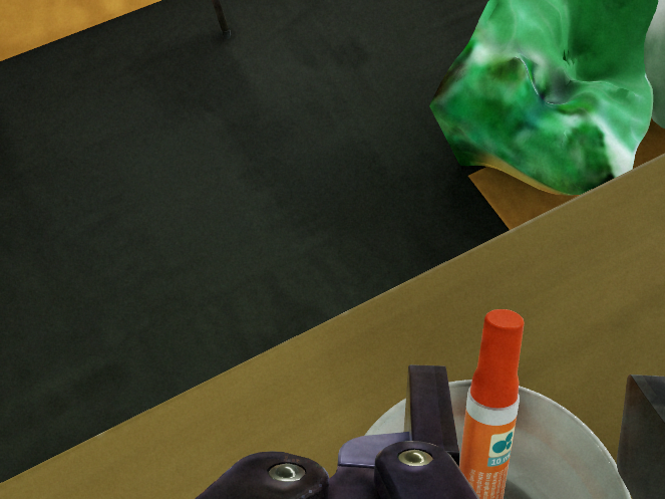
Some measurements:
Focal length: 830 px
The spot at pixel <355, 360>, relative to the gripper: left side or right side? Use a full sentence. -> To center on the spot at pixel <355, 360>, the arm must translate left.
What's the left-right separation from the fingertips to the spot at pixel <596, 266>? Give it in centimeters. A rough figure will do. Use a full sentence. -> Lining my fingers up with the spot at pixel <596, 266> takes a sideways move of 7 cm to the right.
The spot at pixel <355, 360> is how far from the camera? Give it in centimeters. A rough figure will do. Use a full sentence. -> The z-distance from the camera to the spot at pixel <355, 360> is 38 cm.
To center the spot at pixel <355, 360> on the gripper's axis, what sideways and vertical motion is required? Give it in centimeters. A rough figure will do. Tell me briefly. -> It's 4 cm to the left and 7 cm down.
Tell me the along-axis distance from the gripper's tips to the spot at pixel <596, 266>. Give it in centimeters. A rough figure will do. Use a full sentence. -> In the gripper's forward direction, the gap from the tips to the spot at pixel <596, 266> measures 24 cm.
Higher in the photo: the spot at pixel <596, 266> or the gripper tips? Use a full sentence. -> The spot at pixel <596, 266> is higher in the photo.
